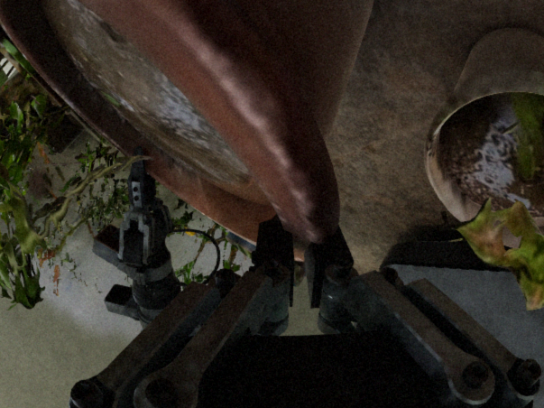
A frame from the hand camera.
Judging from the image, how far is the spot at pixel (341, 331) from the small whitish pot near (533, 121)?
Answer:
Estimated: 5.8 in.
What's the camera depth reading for the spot at pixel (327, 57)?
Answer:
I'd say 3.6 in.
Please tell me whether the large reddish-brown pot near (235, 48) or the small whitish pot near (533, 121) is farther from the camera.
Answer:
The small whitish pot lies farther out.
Along the viewing direction, how far away is the spot at pixel (472, 166)?
Answer:
Around 5.6 in.
From the camera's point of view, which is nearer: the spot at pixel (94, 104) or the spot at pixel (341, 331)?
Answer:
Looks like the spot at pixel (341, 331).
Does the spot at pixel (14, 188) fall at a range of less than 2 in from the camera? Return a boolean.
Answer:
False
camera to the spot at pixel (2, 180) distance pls
Answer:
I'd estimate 8.3 in.
Camera distance of the spot at pixel (518, 326)?
Answer:
It's about 6.3 in away.
